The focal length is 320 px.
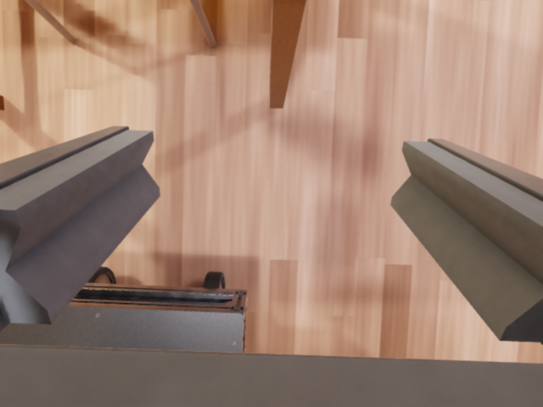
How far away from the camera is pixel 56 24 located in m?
0.902

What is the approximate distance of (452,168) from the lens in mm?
71

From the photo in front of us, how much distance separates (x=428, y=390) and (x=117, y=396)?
20 mm

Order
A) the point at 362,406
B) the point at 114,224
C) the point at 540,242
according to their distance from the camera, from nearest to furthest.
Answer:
the point at 362,406 < the point at 540,242 < the point at 114,224

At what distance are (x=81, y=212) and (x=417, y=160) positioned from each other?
0.271 ft

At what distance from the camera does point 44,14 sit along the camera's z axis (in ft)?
2.804

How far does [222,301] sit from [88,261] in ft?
2.323

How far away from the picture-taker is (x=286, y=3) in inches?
16.65

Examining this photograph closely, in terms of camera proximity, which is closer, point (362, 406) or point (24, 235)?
point (362, 406)

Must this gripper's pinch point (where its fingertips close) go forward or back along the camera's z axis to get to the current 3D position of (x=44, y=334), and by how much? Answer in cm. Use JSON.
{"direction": "forward", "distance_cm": 51.3}

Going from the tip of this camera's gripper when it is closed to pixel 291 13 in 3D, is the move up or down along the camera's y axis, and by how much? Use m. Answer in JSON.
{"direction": "up", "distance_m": 0.251}

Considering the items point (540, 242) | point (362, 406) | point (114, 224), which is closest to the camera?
point (362, 406)

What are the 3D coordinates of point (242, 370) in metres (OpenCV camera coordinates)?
(-0.002, 0.011, 0.022)

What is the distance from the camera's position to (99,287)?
0.739 m

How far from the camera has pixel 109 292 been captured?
2.363 ft

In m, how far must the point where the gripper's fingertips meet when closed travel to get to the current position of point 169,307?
0.609

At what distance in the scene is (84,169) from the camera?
61mm

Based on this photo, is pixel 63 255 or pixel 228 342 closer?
pixel 63 255

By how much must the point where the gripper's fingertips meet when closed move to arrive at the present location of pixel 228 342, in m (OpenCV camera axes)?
(-0.086, 0.289, 0.519)

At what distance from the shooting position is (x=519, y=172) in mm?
67

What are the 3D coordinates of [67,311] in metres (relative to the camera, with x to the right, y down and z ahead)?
(-0.397, 0.210, 0.621)

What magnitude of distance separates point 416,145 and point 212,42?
1022 millimetres

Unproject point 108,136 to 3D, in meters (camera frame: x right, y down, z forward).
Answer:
(-0.043, -0.017, 0.084)

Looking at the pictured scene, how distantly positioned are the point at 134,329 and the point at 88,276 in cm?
65.0

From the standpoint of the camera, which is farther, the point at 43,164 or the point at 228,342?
the point at 228,342

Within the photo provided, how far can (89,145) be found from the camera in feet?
0.247
